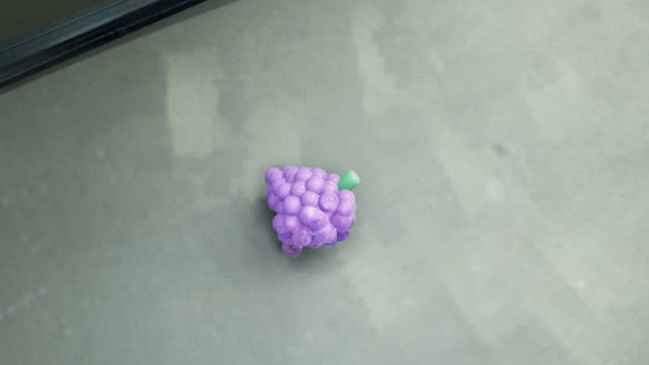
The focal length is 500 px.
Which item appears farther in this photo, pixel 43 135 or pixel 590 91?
pixel 590 91

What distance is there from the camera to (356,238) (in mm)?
321

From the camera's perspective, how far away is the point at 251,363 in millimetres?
290

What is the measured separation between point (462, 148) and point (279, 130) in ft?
0.412

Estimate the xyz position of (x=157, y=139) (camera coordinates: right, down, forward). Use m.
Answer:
(-0.116, -0.030, 0.346)

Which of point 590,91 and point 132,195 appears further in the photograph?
point 590,91

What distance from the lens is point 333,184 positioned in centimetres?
28.6

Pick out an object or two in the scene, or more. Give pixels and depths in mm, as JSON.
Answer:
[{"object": "purple grapes", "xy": [296, 192], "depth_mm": 284}]

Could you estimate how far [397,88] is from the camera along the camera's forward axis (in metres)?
0.366

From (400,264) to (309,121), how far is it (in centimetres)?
11.7

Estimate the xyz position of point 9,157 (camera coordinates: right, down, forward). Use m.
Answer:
(-0.217, -0.017, 0.338)

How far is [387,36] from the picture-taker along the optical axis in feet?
1.259

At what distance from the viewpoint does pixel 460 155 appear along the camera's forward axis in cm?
34.6

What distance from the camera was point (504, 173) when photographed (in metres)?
0.342

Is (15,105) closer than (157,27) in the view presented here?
Yes

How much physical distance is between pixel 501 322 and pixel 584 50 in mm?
214

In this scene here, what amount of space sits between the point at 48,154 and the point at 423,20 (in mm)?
290

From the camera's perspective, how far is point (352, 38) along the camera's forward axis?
382mm
